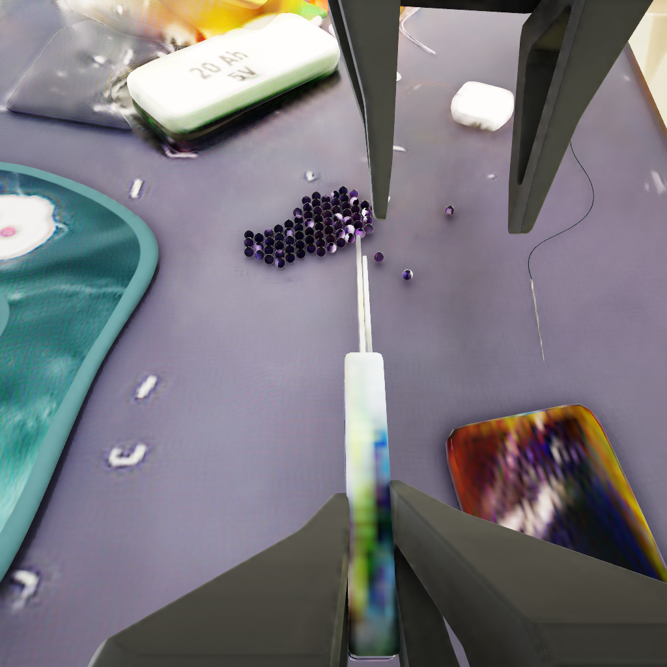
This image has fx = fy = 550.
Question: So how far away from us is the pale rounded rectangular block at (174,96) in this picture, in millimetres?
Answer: It's 369 mm away.

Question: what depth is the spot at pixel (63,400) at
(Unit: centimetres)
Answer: Its depth is about 24.9 cm.

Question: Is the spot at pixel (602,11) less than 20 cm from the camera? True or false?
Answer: true

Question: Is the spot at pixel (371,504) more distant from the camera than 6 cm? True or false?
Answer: true

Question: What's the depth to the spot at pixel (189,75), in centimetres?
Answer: Close to 38.4 cm.

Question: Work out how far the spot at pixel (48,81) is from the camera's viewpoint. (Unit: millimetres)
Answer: Looks like 414 mm.

